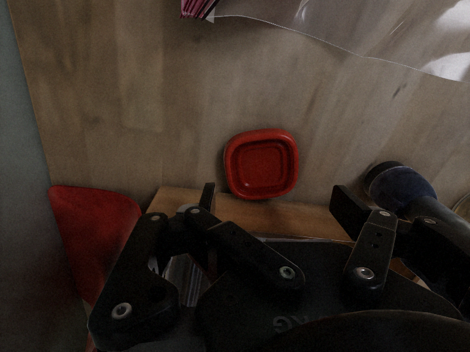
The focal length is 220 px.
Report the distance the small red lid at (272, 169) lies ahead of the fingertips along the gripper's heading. around 1.5 inches
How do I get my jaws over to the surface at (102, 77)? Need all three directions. 5.1 inches left, 3.2 inches up and 1.3 inches forward
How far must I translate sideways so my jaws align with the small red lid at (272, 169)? 0.3 inches right
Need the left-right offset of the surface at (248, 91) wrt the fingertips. 0.6 inches left
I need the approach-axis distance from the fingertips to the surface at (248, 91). around 1.3 inches
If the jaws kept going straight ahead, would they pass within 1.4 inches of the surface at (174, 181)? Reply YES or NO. NO
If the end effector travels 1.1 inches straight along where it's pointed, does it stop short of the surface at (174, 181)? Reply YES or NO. YES
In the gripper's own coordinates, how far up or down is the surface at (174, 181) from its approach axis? 0.4 inches down
